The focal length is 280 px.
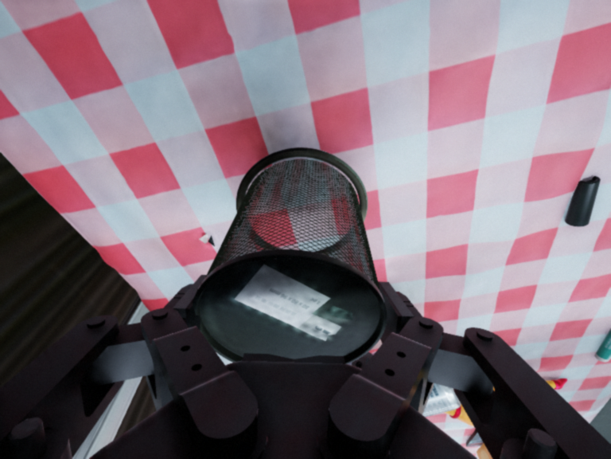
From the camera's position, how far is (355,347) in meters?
0.134

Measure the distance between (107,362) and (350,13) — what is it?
210mm

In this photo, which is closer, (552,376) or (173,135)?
(173,135)

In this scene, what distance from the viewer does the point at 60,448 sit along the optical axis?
6.0 centimetres

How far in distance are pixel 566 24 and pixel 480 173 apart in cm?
10.0

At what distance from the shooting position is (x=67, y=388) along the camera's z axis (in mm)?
71

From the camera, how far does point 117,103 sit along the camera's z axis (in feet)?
0.637

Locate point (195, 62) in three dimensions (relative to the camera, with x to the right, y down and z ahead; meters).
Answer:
(-0.072, -0.109, 0.180)

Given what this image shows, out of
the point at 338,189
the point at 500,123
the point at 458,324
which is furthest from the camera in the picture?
the point at 458,324

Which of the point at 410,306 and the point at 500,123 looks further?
the point at 500,123

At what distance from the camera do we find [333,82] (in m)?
0.189

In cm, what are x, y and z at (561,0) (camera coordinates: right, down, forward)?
(15.2, -13.6, 16.4)

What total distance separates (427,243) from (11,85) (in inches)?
13.64

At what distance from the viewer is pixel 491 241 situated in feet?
0.870

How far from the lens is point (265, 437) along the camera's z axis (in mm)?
57

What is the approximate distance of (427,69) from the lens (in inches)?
7.22

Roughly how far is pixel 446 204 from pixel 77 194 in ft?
1.049
